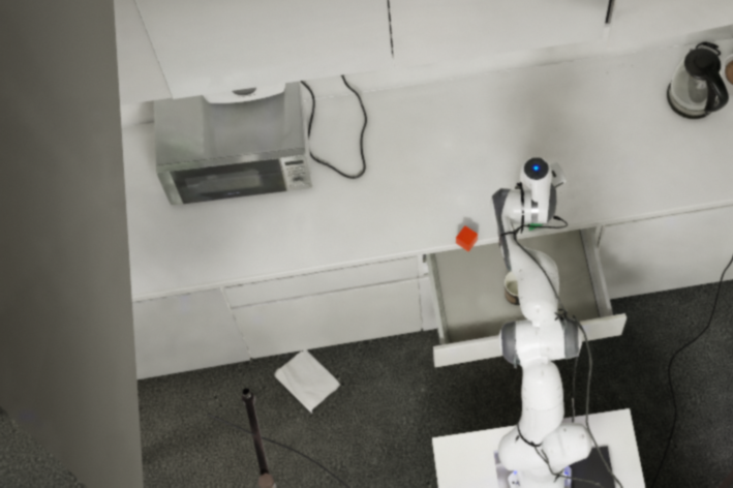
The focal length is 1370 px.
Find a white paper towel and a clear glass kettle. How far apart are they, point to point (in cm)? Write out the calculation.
White paper towel: pixel (316, 388), depth ~ 488.1 cm
Clear glass kettle: pixel (697, 70), depth ~ 427.8 cm
Difference across the image ~ 170.4 cm
Depth difference = 488.1 - 427.8 = 60.3 cm
Distance = sqrt(difference across the image**2 + depth difference**2) = sqrt(170.4**2 + 60.3**2) = 180.8 cm
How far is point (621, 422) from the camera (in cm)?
412.0
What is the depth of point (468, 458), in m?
4.05
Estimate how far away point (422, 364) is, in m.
4.95
